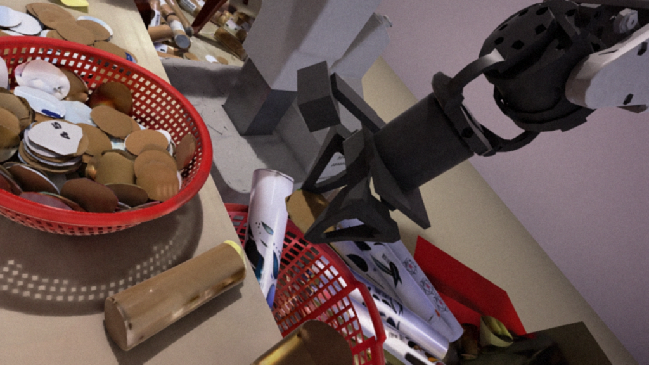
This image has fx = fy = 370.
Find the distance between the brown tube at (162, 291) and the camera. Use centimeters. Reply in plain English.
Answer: I'd say 40.7 cm.
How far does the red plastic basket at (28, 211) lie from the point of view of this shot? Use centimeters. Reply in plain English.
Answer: The red plastic basket at (28, 211) sits about 33.5 cm away.
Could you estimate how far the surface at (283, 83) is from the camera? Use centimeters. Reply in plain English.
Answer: Approximately 91.9 cm.
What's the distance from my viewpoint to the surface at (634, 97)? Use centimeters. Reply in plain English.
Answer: Around 22.5 cm.
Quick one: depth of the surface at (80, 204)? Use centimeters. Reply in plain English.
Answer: Depth: 39.2 cm.
